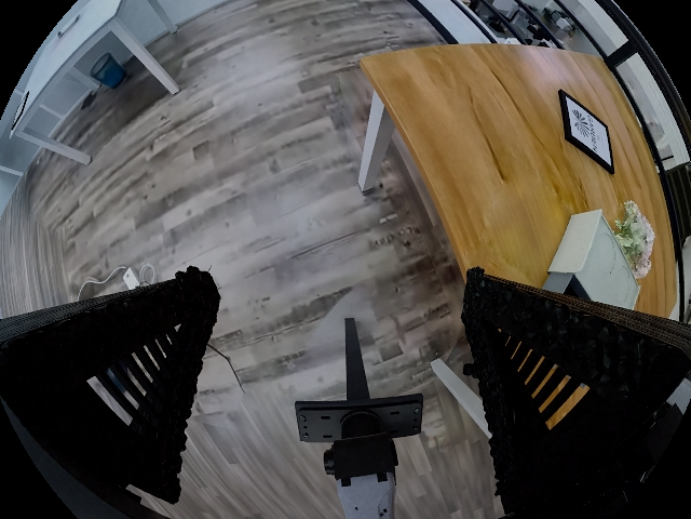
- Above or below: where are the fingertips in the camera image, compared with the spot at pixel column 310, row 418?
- above
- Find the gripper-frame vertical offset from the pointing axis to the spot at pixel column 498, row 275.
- down by 147 mm
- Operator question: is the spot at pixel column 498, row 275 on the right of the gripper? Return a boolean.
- true
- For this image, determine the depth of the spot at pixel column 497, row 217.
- ~371 mm
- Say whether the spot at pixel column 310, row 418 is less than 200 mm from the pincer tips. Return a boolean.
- false
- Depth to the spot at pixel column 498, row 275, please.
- ~370 mm
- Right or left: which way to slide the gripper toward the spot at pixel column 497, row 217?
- right
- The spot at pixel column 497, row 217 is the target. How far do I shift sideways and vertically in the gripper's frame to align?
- right by 255 mm, down by 64 mm
